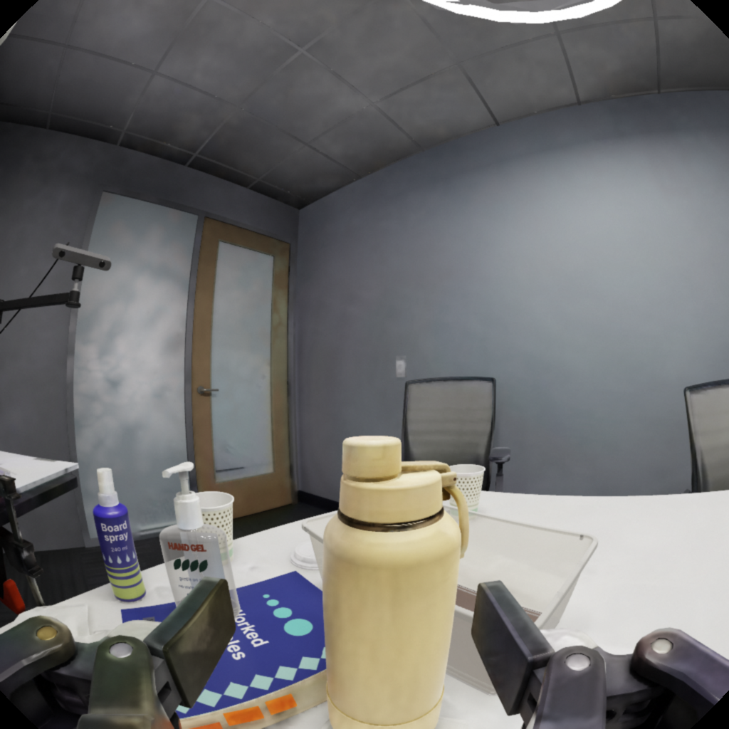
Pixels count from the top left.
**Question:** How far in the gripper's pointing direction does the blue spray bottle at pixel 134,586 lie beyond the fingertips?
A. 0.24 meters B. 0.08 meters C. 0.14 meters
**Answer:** A

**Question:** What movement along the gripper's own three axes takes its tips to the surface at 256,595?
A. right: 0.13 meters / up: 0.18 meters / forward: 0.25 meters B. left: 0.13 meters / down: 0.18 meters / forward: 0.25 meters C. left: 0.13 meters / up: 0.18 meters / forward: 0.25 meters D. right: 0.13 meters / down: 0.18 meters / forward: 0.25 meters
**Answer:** B

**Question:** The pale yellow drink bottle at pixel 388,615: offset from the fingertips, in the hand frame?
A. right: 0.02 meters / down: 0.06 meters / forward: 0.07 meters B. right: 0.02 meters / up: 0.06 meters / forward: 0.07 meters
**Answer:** A

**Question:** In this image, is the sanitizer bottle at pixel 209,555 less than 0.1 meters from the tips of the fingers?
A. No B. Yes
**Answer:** A

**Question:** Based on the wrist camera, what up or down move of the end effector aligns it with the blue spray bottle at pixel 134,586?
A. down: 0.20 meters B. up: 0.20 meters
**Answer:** A

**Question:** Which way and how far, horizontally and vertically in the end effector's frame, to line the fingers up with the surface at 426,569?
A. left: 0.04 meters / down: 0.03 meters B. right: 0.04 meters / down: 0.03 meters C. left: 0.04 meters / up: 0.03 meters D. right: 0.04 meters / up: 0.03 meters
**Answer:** B

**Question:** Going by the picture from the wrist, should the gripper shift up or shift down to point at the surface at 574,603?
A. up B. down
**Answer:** B

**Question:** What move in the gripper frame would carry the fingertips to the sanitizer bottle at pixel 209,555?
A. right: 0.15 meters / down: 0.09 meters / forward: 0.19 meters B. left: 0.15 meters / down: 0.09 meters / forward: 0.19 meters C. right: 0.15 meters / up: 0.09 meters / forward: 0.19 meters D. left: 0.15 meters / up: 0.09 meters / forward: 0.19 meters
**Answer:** B

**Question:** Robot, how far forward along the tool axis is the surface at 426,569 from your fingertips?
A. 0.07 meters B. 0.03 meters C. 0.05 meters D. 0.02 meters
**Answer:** A

